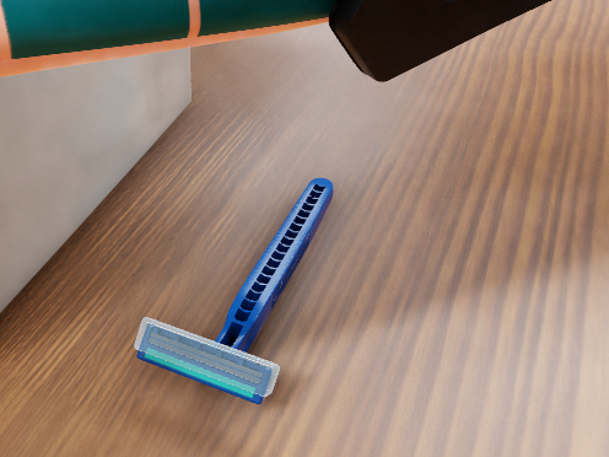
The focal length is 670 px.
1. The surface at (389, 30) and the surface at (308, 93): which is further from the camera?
the surface at (308, 93)
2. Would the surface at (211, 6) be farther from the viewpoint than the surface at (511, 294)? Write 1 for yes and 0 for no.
0
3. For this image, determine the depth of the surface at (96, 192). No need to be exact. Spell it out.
twenty-five centimetres
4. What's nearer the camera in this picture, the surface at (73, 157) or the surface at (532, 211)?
the surface at (73, 157)
